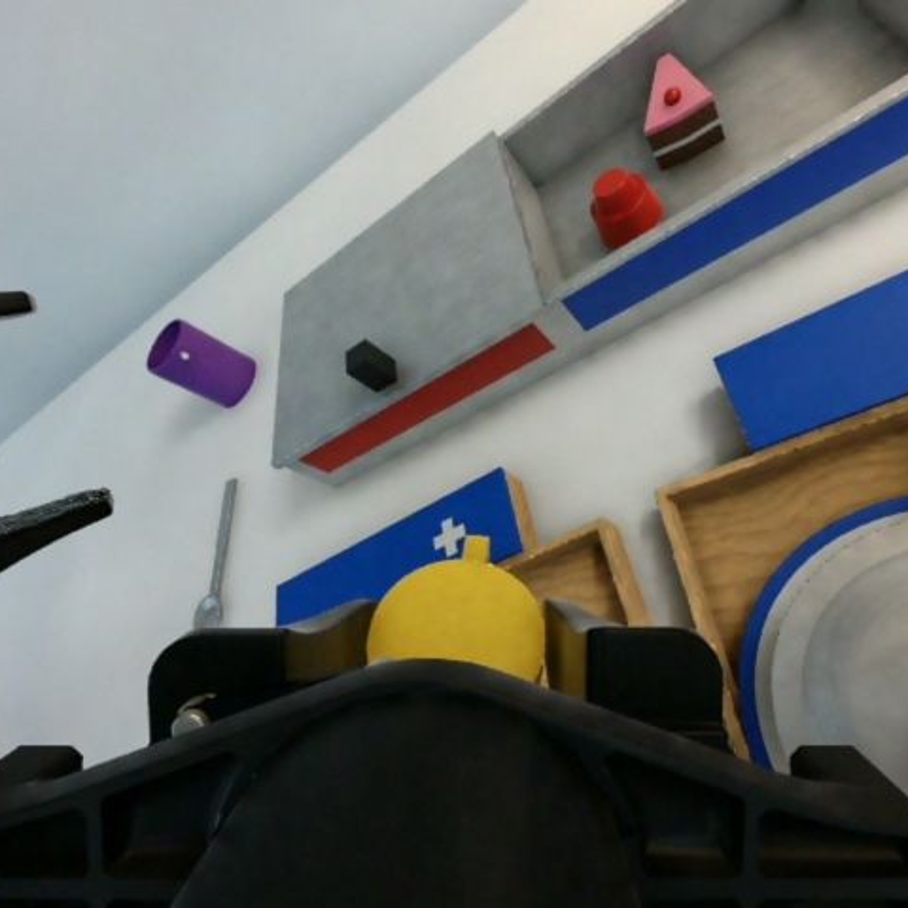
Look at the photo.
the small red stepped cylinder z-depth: 26.9 centimetres.
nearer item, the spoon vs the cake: The cake.
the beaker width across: 4.8 centimetres.
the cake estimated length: 5.3 centimetres.
